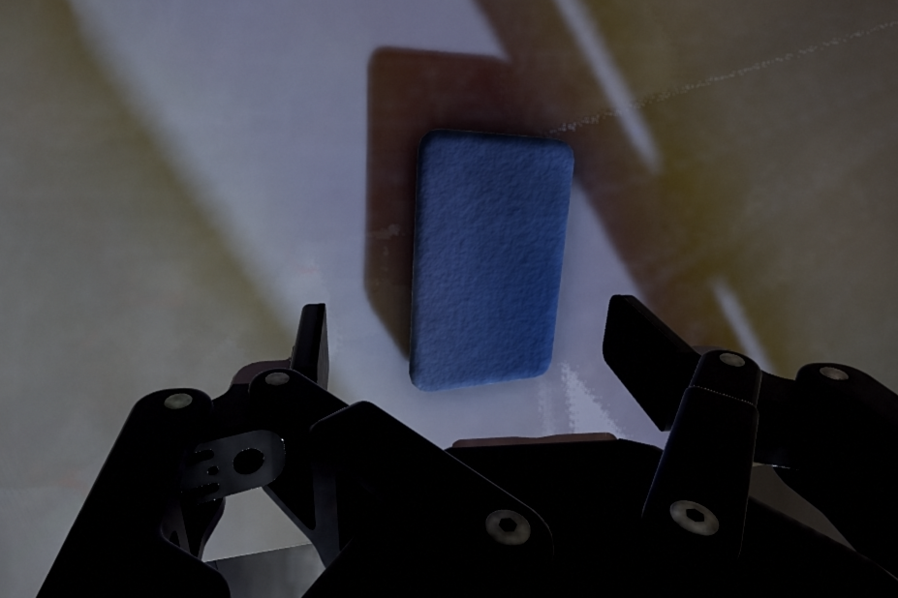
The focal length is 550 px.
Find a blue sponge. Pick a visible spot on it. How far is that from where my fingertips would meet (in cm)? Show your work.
Where the fingertips would meet: pixel (464, 310), depth ≈ 17.2 cm
Blue sponge: pixel (468, 176), depth ≈ 21.0 cm
Ahead = object depth − fingertip depth = 21.0 − 17.2 = 3.8 cm
Right of the fingertips ≈ 0.5 cm
Down from the fingertips ≈ -4.9 cm
Straight-line distance = √(ahead² + right² + down²) = √(3.8² + 0.5² + (-4.9)²) = 6.2 cm
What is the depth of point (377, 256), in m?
0.236
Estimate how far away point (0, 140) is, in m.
0.229
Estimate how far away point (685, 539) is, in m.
0.069
